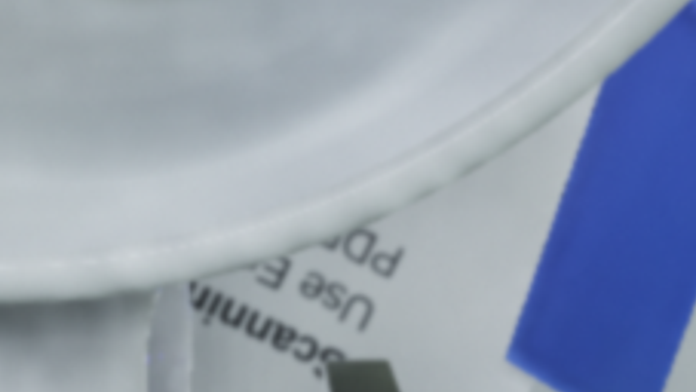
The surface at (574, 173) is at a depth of 164 millimeters.
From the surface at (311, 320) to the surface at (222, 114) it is 43 millimeters.
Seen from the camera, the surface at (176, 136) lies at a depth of 127 millimeters.
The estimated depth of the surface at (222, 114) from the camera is 130 millimeters.
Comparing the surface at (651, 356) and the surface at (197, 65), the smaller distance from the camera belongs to the surface at (197, 65).
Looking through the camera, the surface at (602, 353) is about 166 millimeters away.
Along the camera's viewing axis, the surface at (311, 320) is 161 millimeters out.
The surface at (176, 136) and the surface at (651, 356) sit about 81 millimeters from each other.
